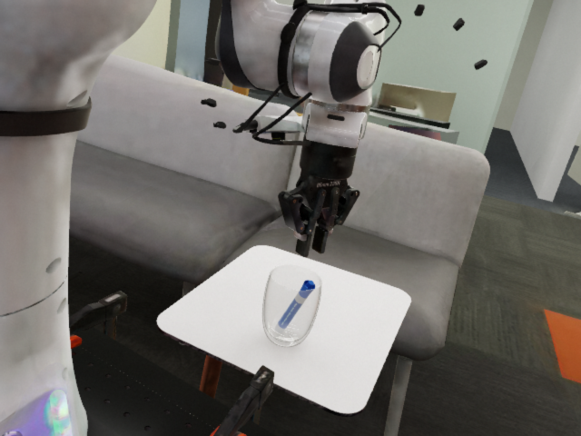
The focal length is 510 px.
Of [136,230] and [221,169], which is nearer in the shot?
[136,230]

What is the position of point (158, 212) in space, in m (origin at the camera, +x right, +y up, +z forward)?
(-0.432, 0.019, 1.678)

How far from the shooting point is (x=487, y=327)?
7.360ft

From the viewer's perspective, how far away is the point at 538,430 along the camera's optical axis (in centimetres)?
168.4

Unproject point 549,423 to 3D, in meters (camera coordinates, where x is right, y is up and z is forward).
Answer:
(0.870, -0.690, 1.722)

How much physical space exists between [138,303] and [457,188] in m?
1.236

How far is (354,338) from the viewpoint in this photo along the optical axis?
0.872 meters

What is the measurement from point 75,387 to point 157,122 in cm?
187.9

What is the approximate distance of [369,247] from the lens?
171.3 cm

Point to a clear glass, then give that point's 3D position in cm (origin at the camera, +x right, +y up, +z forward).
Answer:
(297, 314), at (1.0, -14.4, 76.5)

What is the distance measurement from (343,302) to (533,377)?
1.353 m

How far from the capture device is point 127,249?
1.619 meters

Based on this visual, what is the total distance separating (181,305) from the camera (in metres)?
0.873

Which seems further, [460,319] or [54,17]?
[460,319]

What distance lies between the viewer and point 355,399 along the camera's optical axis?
0.731 metres

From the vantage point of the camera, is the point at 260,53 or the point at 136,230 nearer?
the point at 260,53

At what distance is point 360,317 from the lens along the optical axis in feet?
3.075

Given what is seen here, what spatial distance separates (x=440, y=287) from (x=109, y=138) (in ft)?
5.080
